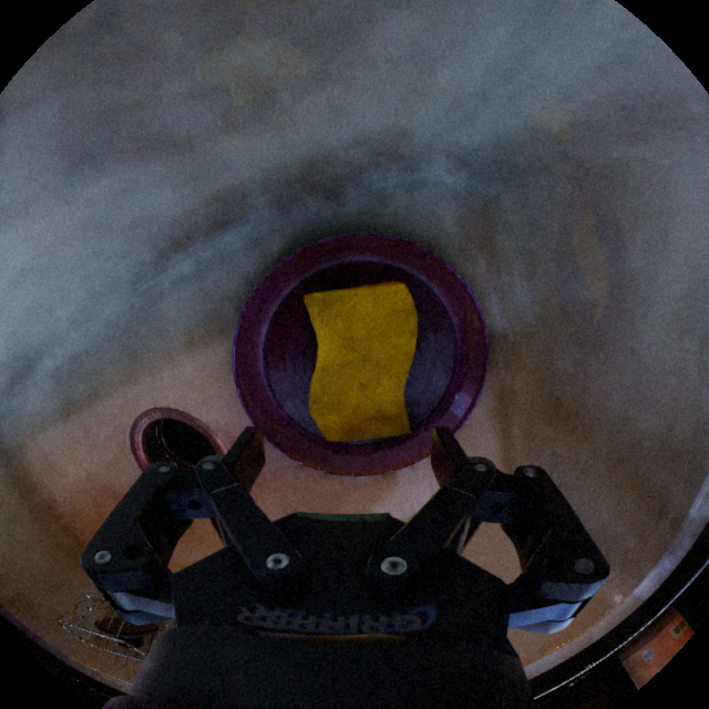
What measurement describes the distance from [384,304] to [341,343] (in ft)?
0.128

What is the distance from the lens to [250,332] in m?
0.206

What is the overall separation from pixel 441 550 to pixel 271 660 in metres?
0.053

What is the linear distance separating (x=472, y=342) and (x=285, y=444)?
0.166 m

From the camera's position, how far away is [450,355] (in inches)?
9.04

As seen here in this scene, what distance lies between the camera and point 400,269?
207mm

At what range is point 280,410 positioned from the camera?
23.5cm

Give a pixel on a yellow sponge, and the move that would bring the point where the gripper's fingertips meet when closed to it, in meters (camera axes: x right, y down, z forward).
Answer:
[349,340], offset (0.001, -0.052, 0.043)

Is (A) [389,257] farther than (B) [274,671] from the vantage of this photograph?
Yes

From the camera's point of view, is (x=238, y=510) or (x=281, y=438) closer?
(x=238, y=510)

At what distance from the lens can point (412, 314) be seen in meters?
0.204

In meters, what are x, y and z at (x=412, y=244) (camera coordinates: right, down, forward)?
(0.037, -0.070, 0.182)

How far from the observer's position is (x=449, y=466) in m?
0.115

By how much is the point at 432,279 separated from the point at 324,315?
0.081 m

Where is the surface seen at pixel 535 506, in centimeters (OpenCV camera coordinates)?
(5.9, 5.0, 7.8)

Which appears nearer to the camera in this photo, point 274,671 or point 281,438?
point 274,671

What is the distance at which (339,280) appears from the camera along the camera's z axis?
0.207m

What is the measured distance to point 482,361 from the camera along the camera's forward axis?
216mm
